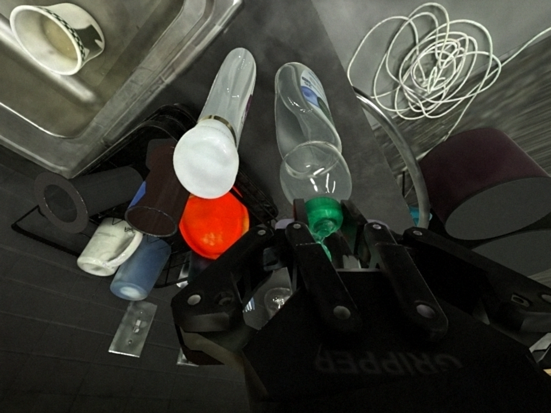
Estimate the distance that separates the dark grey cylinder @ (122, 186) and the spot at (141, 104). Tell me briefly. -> About 13.0 cm apart.
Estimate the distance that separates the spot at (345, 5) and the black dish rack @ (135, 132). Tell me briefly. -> About 107.5 cm apart.
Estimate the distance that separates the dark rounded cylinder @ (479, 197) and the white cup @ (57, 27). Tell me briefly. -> About 155.8 cm apart.
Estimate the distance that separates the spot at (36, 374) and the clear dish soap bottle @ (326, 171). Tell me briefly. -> About 58.0 cm apart.
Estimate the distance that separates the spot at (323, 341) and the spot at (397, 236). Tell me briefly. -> About 8.0 cm apart.
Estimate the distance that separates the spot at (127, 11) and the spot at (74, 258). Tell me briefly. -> About 48.1 cm apart.
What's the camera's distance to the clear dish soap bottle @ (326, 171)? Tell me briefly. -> 16.1 cm from the camera.
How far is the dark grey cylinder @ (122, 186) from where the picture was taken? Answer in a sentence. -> That's 34.3 cm.
